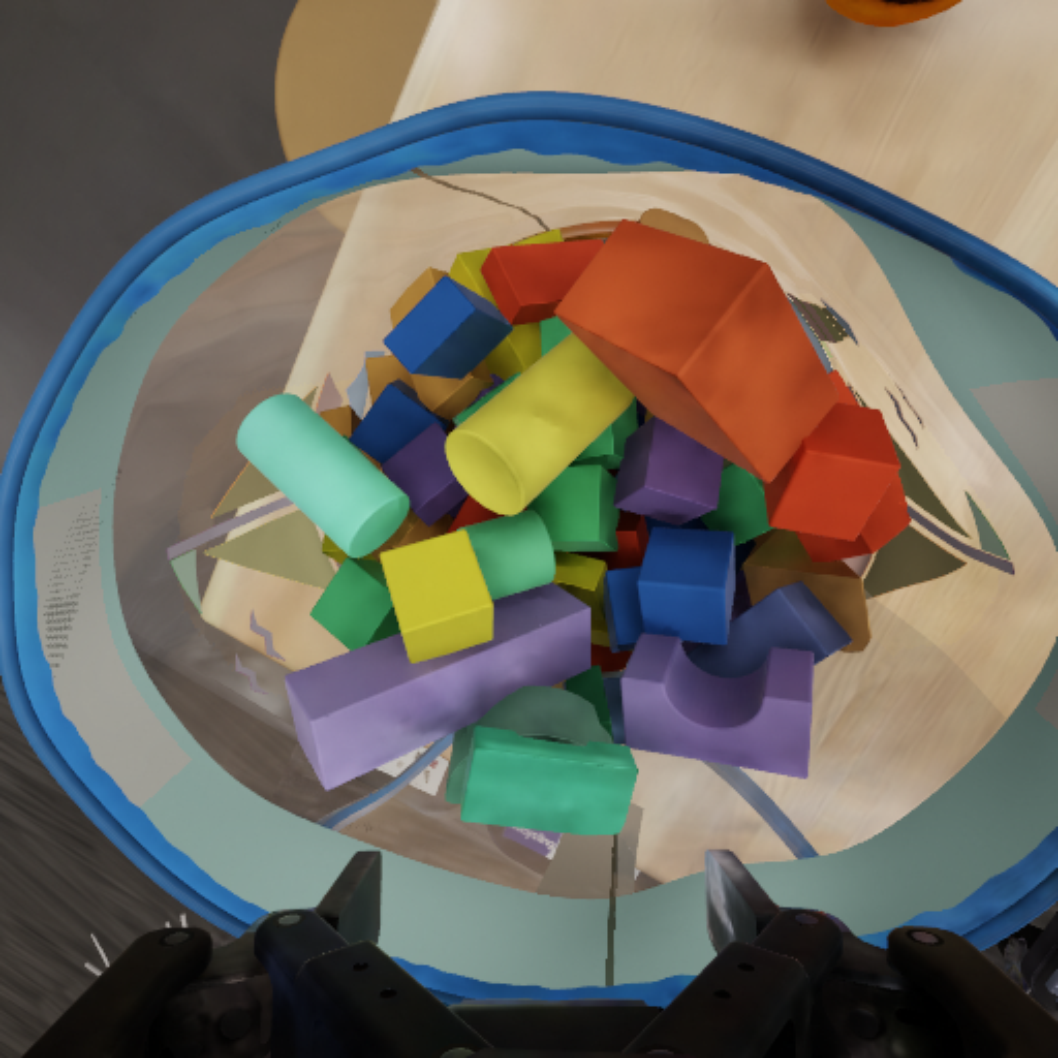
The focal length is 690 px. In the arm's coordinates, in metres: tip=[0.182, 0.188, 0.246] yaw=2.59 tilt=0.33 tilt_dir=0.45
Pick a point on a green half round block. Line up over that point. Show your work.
Green half round block: pixel (569, 711)
Where the gripper would land: (601, 634)
Gap right in the picture ≈ -0.009 m
Gap up in the picture ≈ -0.009 m
Picture right, in the arm's axes = (cos(yaw), sin(yaw)) = (cos(2.59), sin(2.59)) = (-0.852, 0.524)
Picture up, in the arm's axes = (-sin(yaw), cos(yaw)) = (-0.524, -0.852)
Move = gap right · picture right + gap up · picture up = -0.009 · (-0.852, 0.524) + (-0.009) · (-0.524, -0.852) = (0.012, 0.003) m
Target = tip + move = (0.182, 0.188) + (0.012, 0.003) = (0.194, 0.191) m
Length of the move = √(0.012² + 0.003²) = 0.012 m
Already lined up (within 0.02 m)? 0.012 < 0.02, so yes
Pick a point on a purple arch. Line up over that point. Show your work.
Purple arch: pixel (775, 732)
Where the gripper would land: (601, 634)
Gap right in the picture ≈ 0.074 m
Gap up in the picture ≈ -0.002 m
Picture right, in the arm's axes = (cos(yaw), sin(yaw)) = (cos(2.59), sin(2.59)) = (-0.852, 0.524)
Picture up, in the arm's axes = (-sin(yaw), cos(yaw)) = (-0.524, -0.852)
Move = gap right · picture right + gap up · picture up = 0.074 · (-0.852, 0.524) + (-0.002) · (-0.524, -0.852) = (-0.062, 0.040) m
Target = tip + move = (0.182, 0.188) + (-0.062, 0.040) = (0.120, 0.228) m
Length of the move = √((-0.062)² + 0.040²) = 0.074 m
Already lined up (within 0.02 m)? 0.074 ≥ 0.02, so no
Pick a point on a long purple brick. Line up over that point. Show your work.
Long purple brick: pixel (540, 639)
Where the gripper would land: (601, 634)
Gap right in the picture ≈ -0.023 m
Gap up in the picture ≈ 0.019 m
Picture right, in the arm's axes = (cos(yaw), sin(yaw)) = (cos(2.59), sin(2.59)) = (-0.852, 0.524)
Picture up, in the arm's axes = (-sin(yaw), cos(yaw)) = (-0.524, -0.852)
Move = gap right · picture right + gap up · picture up = -0.023 · (-0.852, 0.524) + 0.019 · (-0.524, -0.852) = (0.010, -0.028) m
Target = tip + move = (0.182, 0.188) + (0.010, -0.028) = (0.192, 0.160) m
Length of the move = √(0.010² + (-0.028)²) = 0.030 m
Already lined up (within 0.02 m)? 0.030 ≥ 0.02, so no
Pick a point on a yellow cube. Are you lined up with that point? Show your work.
Yellow cube: pixel (449, 610)
Where the gripper would land: (601, 634)
Gap right in the picture ≈ -0.050 m
Gap up in the picture ≈ 0.045 m
Picture right, in the arm's axes = (cos(yaw), sin(yaw)) = (cos(2.59), sin(2.59)) = (-0.852, 0.524)
Picture up, in the arm's axes = (-sin(yaw), cos(yaw)) = (-0.524, -0.852)
Move = gap right · picture right + gap up · picture up = -0.050 · (-0.852, 0.524) + 0.045 · (-0.524, -0.852) = (0.019, -0.065) m
Target = tip + move = (0.182, 0.188) + (0.019, -0.065) = (0.201, 0.123) m
Length of the move = √(0.019² + (-0.065)²) = 0.068 m
Lined up (within 0.02 m)? 0.068 ≥ 0.02, so no
